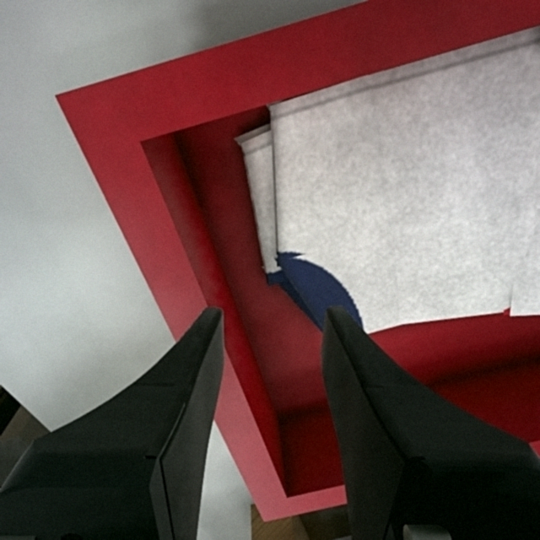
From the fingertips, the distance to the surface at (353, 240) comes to 10.7 cm.
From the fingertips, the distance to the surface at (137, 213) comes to 7.5 cm.
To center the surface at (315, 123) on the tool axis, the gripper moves 2.3 cm to the right and 5.4 cm up.
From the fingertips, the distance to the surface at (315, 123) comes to 11.2 cm.
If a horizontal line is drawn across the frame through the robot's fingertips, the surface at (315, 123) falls above it.
